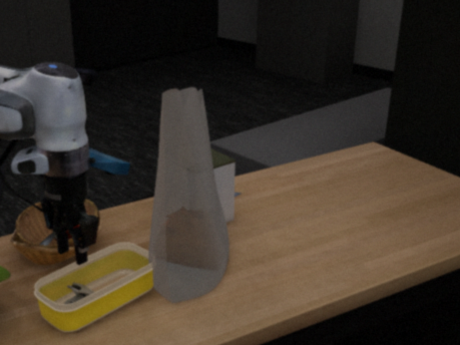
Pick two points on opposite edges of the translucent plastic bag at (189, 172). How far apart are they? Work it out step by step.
Actual size ≈ 40.5 cm
Edge pixels: (189, 87), (189, 300)
Size in the image = 300 - 87 = 213 px
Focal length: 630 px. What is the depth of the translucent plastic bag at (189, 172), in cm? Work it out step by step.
Depth = focal length · actual size / size in the image = 630 · 40.5 / 213 = 119.8 cm
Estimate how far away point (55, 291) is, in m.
1.231
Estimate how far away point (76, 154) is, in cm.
105.5
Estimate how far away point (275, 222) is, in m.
1.511
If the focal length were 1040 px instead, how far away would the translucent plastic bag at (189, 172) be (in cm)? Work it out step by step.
Depth = focal length · actual size / size in the image = 1040 · 40.5 / 213 = 197.7 cm
